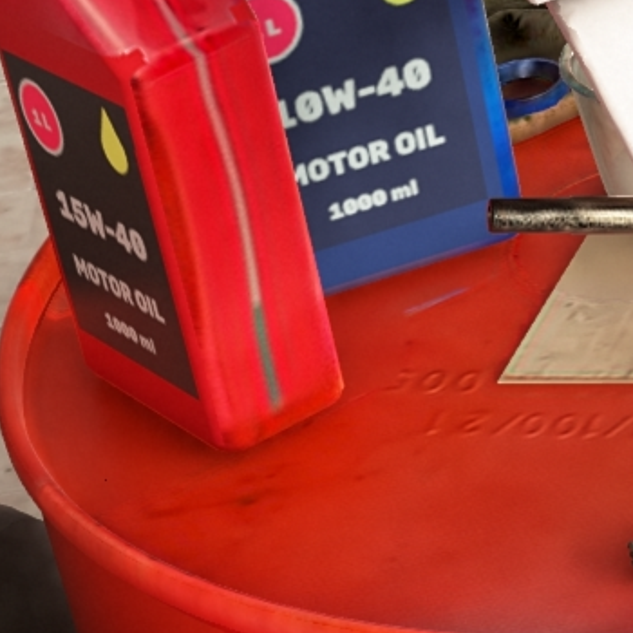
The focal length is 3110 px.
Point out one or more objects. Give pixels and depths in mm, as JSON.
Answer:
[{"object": "red oil bottle", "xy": [198, 232], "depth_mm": 1056}]

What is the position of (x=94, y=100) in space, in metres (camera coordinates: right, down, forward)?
(-0.075, -0.073, 1.055)

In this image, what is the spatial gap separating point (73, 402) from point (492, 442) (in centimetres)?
17.6

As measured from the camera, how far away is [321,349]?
110.0cm

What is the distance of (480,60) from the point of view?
1.16m

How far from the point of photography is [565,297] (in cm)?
114.6

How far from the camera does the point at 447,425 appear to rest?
1.09m

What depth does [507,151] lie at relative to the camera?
1.18m

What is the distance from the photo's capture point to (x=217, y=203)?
1.06m

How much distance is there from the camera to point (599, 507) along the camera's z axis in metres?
1.02

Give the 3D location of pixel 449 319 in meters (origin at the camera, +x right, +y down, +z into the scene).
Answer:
(0.049, 0.001, 1.155)

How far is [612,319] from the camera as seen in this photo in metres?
1.12

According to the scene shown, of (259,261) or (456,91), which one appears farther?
(456,91)

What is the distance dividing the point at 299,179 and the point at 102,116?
0.13 meters

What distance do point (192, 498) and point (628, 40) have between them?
0.28 meters

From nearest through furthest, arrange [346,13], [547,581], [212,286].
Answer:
[547,581]
[212,286]
[346,13]

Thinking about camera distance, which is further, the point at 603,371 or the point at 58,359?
the point at 58,359

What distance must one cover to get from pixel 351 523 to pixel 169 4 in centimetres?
18.4
